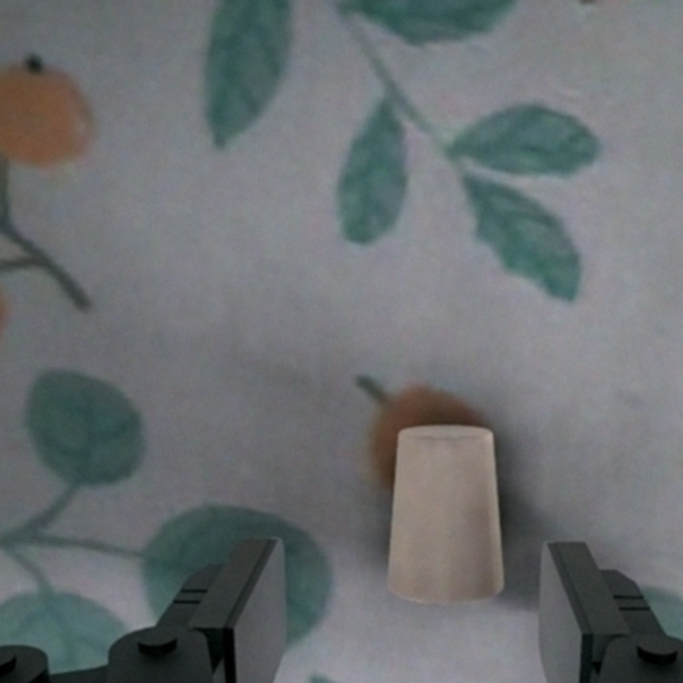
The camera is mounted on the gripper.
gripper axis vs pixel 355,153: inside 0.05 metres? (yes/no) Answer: No.
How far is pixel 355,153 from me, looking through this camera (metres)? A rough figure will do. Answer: Pixel 355,153 sits about 0.15 metres away.
